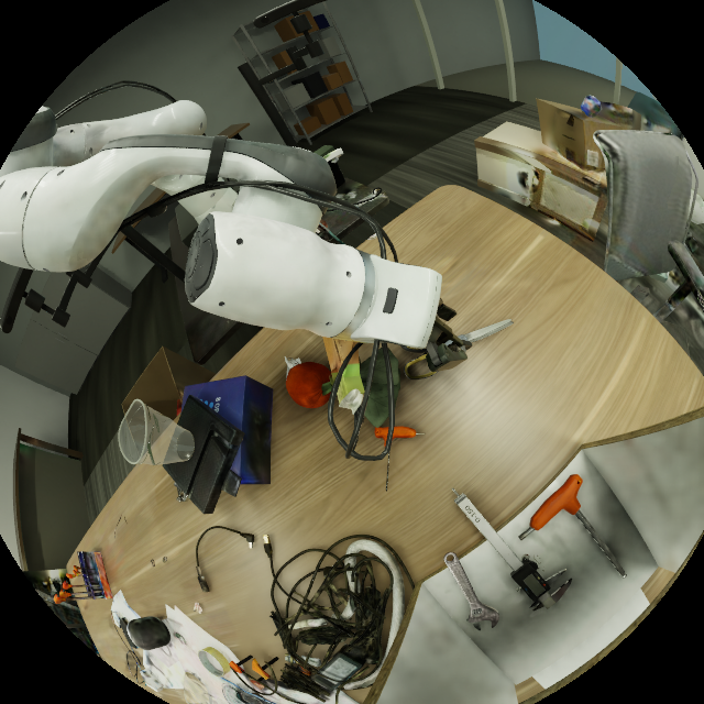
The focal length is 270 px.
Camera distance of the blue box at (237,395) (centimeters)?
Approximately 41.6 cm.
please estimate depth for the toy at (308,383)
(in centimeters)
Approximately 39.6 cm.
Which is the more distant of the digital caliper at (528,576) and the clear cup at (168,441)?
The clear cup.
